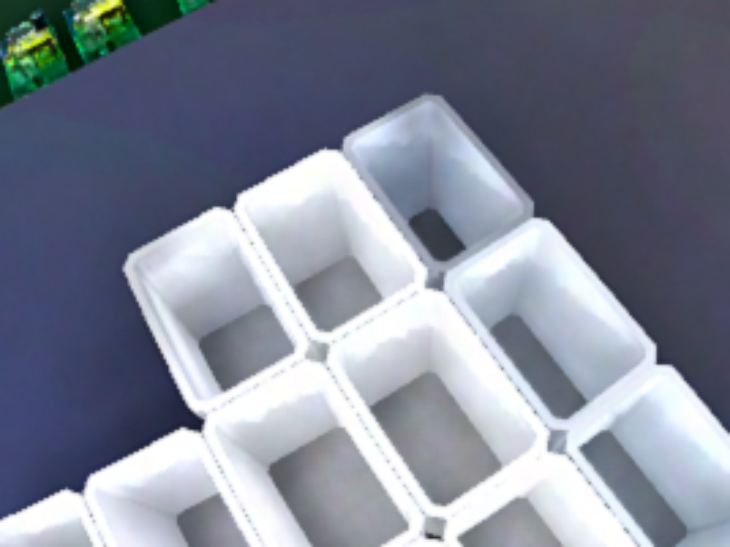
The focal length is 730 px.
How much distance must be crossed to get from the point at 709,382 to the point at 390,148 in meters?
0.097

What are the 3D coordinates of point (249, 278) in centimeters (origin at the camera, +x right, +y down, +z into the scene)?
(-2.7, 0.2, 16.8)

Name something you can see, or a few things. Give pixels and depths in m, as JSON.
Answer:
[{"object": "empty case", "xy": [434, 387], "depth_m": 0.170}]

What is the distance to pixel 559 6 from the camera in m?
0.219

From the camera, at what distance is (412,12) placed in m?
0.222

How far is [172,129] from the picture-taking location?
0.210 m

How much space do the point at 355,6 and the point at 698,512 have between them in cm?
17.9

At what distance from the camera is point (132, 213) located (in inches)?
7.82

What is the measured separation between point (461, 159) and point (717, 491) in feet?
0.285

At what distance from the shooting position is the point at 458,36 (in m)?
0.216

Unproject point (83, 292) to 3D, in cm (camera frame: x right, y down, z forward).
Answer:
(-7.6, 0.7, 18.9)

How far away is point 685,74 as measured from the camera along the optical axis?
0.204 meters

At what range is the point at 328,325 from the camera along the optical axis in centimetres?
17.9

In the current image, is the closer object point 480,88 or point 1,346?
point 1,346

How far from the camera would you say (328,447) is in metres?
0.166

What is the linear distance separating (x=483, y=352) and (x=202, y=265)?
6.3cm
